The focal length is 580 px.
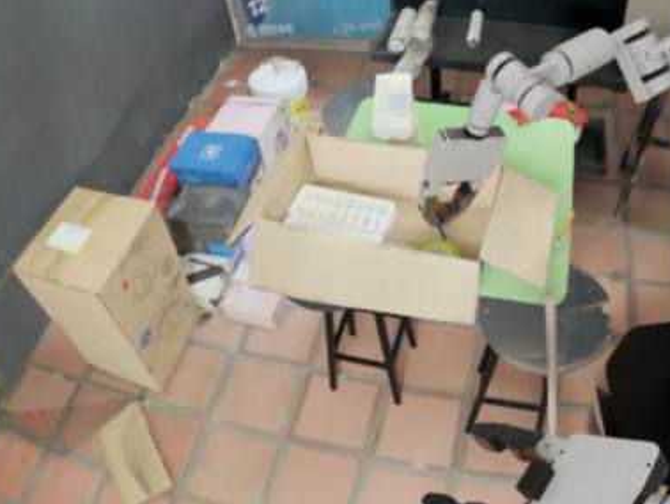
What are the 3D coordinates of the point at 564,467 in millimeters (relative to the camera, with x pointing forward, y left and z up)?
(595, -255, -251)

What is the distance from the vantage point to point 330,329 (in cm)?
162.9

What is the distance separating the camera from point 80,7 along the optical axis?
2071 millimetres

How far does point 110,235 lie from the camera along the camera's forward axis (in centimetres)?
166.7

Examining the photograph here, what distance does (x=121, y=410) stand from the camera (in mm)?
1911

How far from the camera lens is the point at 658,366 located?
1.480 metres

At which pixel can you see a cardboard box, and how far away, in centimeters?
(176, 311), 198.7 centimeters

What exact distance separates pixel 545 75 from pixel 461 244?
0.480m

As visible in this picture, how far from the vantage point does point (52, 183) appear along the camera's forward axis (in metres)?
2.139

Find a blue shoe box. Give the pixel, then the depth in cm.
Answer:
(201, 165), 215.8 cm

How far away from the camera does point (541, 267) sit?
1.114 m

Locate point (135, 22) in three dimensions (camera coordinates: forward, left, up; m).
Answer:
(2.438, 0.943, 1.042)

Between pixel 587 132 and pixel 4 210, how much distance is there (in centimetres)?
234.1

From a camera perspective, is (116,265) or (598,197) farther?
(598,197)

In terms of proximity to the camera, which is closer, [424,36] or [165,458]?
[165,458]

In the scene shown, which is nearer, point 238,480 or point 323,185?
point 323,185

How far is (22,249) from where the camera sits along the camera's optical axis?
2.029 metres

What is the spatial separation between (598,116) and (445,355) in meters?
1.518

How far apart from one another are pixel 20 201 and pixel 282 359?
1151 mm
